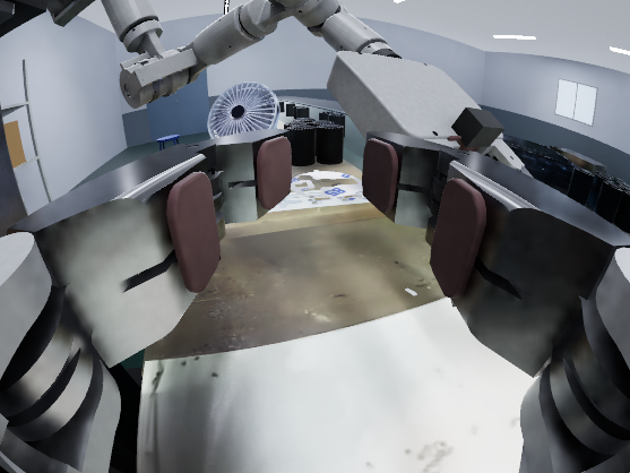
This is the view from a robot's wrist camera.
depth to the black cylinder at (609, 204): 14 inches
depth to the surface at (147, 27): 14 inches
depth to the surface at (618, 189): 13 inches
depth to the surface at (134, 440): 11 inches
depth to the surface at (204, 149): 3 inches
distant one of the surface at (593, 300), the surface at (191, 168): the surface at (191, 168)
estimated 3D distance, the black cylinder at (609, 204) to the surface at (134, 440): 40 inches
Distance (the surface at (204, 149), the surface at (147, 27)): 21 inches
